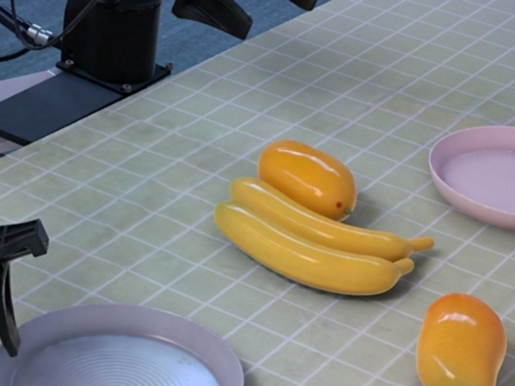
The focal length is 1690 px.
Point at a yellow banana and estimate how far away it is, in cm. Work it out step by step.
Pixel: (245, 235)
Opposite edges: (215, 223), (394, 284)
Size in pixels = sqrt((394 - 215)^2 + (284 - 223)^2) = 189 px
Real size: about 16.6 cm
Depth = focal length * real size / size in pixels = 1690 * 16.6 / 189 = 148.4 cm
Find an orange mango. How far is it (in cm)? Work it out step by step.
Pixel: (455, 352)
Opposite edges: (418, 338), (501, 363)
Size in pixels = sqrt((501 - 418)^2 + (363 - 338)^2) = 87 px
Real size: about 6.4 cm
Depth = focal length * real size / size in pixels = 1690 * 6.4 / 87 = 124.3 cm
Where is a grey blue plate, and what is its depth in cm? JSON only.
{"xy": [66, 367], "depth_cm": 126.7}
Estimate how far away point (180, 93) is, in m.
1.706
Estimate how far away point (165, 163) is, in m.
1.568
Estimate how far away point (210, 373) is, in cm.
127.2
